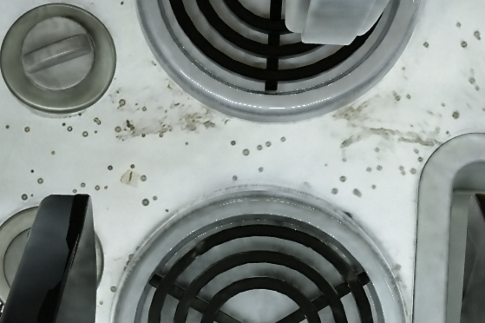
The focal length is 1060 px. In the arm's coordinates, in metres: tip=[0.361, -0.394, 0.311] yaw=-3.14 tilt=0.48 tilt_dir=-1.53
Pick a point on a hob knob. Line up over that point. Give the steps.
Hob knob: pixel (53, 54)
Going straight down, the gripper lands at: (250, 248)
Gap right in the picture ≈ -0.090 m
Gap up in the picture ≈ 0.088 m
Picture right, in the arm's axes = (cos(yaw), sin(yaw)) = (cos(-3.14), sin(-3.14)) = (-1.000, -0.002)
Picture up, in the arm's axes = (-sin(yaw), cos(yaw)) = (0.002, -1.000)
Move = gap right · picture right + gap up · picture up = -0.090 · (-1.000, -0.002) + 0.088 · (0.002, -1.000) = (0.090, -0.088) m
Target = tip + move = (0.361, -0.394) + (0.090, -0.088) = (0.451, -0.482) m
Distance to move = √(0.090² + (-0.088)²) = 0.126 m
Lined up already (within 0.02 m)? 0.126 ≥ 0.02, so no
